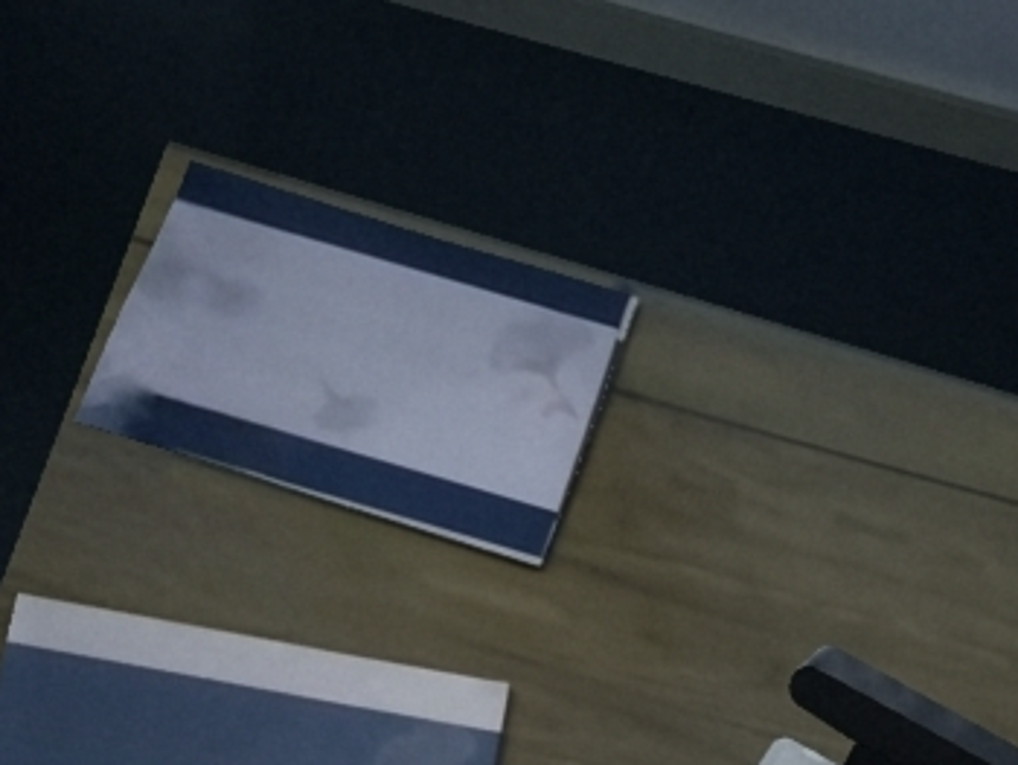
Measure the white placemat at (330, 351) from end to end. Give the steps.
Real size ≈ 42.8 cm
Endpoints: (131, 289), (589, 432)
Size in pixels = sqrt((589 - 131)^2 + (432 - 289)^2) = 480 px
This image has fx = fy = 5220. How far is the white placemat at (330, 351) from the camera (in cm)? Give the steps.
Distance = focal length * real size / size in pixels = 5220 * 42.8 / 480 = 465.4 cm
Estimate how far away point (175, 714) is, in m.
4.455
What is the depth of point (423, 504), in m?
4.569
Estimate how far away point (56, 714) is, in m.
4.445
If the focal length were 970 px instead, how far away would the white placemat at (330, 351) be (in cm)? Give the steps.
Distance = focal length * real size / size in pixels = 970 * 42.8 / 480 = 86.5 cm
